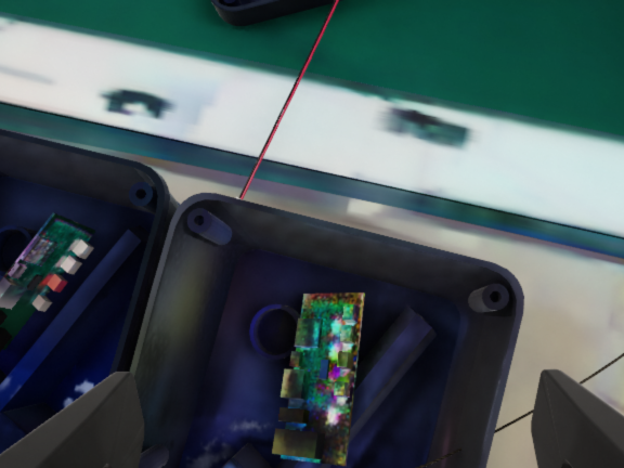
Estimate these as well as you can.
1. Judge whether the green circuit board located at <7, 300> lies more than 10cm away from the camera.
Yes
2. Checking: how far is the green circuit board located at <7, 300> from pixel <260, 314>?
12.2cm
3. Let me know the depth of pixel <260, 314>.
31.8cm
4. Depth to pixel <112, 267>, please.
31.6cm
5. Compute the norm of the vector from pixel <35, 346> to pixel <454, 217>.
21.8cm
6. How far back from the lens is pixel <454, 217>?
33.1cm
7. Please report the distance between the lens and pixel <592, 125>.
32.7cm
